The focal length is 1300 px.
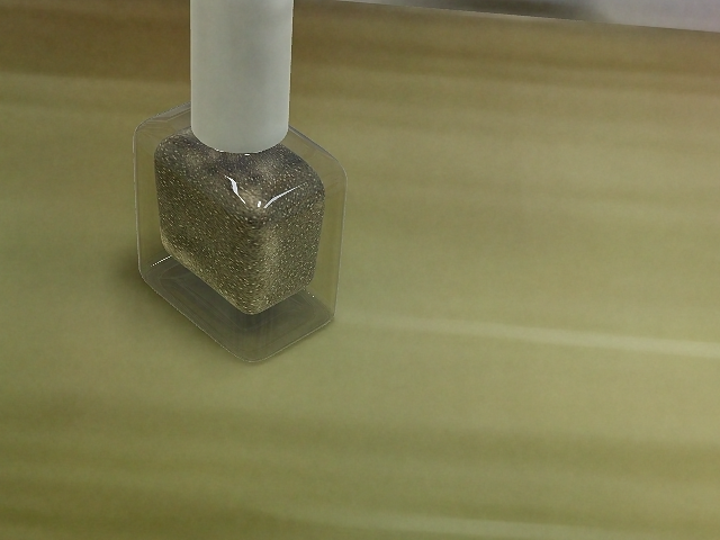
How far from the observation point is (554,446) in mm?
219

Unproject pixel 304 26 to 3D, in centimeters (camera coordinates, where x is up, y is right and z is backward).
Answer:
(6.0, -1.4, -32.3)

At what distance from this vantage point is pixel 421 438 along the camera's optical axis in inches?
8.60

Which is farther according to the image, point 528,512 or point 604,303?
point 604,303

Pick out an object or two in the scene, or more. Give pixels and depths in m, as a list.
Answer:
- white polish cap (223, 86): 0.205 m
- glittery nail polish bottle (269, 244): 0.212 m

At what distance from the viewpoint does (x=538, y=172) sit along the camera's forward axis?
28.2cm

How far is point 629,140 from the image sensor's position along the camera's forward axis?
294mm

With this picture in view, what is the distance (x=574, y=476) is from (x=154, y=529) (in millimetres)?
69

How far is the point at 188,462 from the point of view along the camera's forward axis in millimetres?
211

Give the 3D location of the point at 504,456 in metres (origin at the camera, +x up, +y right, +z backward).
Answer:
(-0.031, 0.024, -0.217)

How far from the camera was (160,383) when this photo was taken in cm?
22.4

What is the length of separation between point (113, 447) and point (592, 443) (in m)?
0.080

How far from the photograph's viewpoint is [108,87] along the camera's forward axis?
295mm

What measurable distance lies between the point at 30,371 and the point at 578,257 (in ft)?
0.355

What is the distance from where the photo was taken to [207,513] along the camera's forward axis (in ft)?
0.666

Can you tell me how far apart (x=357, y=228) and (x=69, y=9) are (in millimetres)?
107

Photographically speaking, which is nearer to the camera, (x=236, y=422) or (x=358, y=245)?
(x=236, y=422)

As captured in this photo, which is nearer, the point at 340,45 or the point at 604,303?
the point at 604,303
